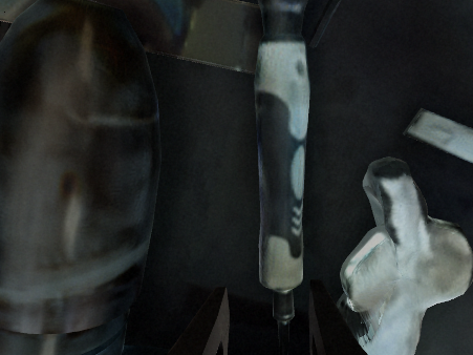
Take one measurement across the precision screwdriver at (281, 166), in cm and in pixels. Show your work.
Real span ≈ 1.5 cm
Edge pixels: (259, 166), (304, 166)
Span in the image = 304 - 259 = 45 px
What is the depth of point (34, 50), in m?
0.102
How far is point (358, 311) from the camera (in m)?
0.148
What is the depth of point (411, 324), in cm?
13.8
